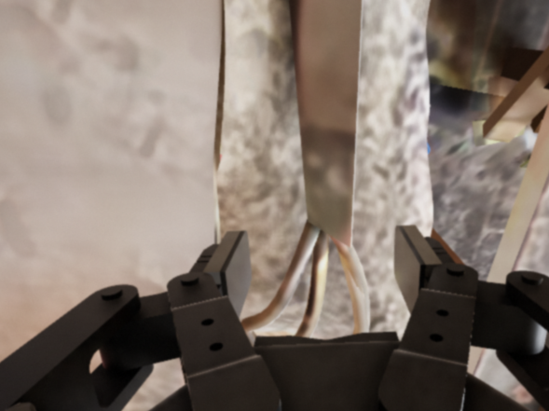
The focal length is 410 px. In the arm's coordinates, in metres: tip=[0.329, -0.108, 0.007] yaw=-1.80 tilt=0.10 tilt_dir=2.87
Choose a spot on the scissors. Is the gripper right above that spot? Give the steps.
Scissors: at (318, 23)
Going straight down, the gripper lands at: (321, 206)
Gap right in the picture ≈ 0.000 m
Gap up in the picture ≈ 0.078 m
Picture right, in the arm's axes = (cos(yaw), sin(yaw)) = (cos(-1.80), sin(-1.80)) = (-0.227, -0.974)
Picture up, in the arm's axes = (-sin(yaw), cos(yaw)) = (0.974, -0.227)
Move = gap right × picture right + gap up × picture up = 0.000 × (-0.227, -0.974) + 0.078 × (0.974, -0.227) = (0.076, -0.018) m
Target = tip + move = (0.329, -0.108) + (0.076, -0.018) = (0.405, -0.126) m
Distance to move = √(0.076² + (-0.018)²) = 0.078 m
Lined up (within 0.02 m)? 0.078 ≥ 0.02, so no
